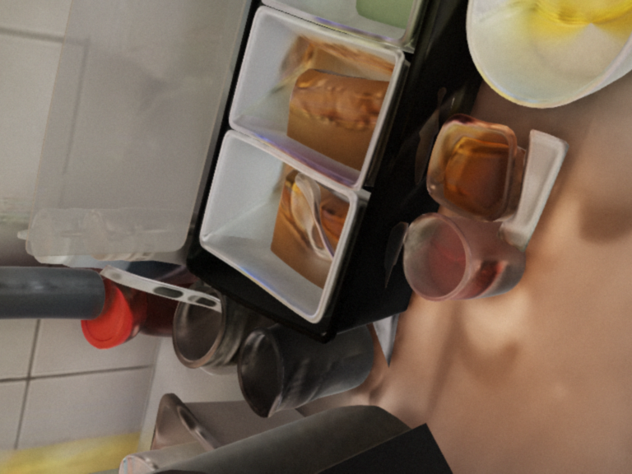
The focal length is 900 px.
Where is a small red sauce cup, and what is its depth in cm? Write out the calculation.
Pixel: (462, 267)
Endpoints: (414, 291), (552, 185)
Apparent size = √((552 - 414)² + (291 - 185)²) = 174 px
Physical size ≈ 10.3 cm
Distance = focal length × physical size / apparent size = 900 × 10.3 / 174 = 53.3 cm
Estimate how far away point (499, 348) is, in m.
0.580
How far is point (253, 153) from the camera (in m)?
0.666
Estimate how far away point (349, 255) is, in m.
0.573
